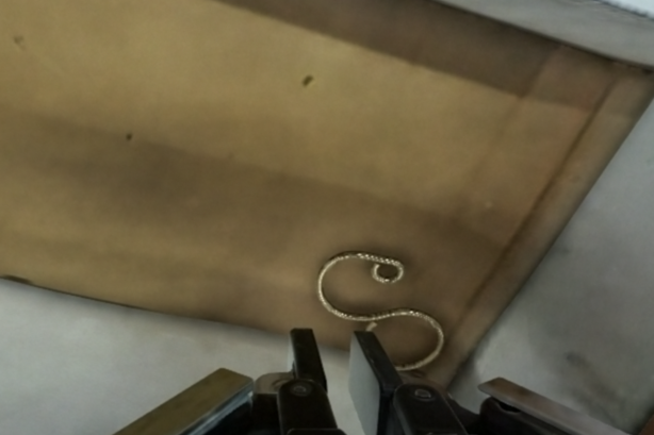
* **pixel (363, 69) left-right relation to gripper:** right
* **the metal wire hook side-to-side offset relative to the gripper (centimeters; positive means right):** +4.6
* **pixel (419, 351) L/R of the jaws:** right
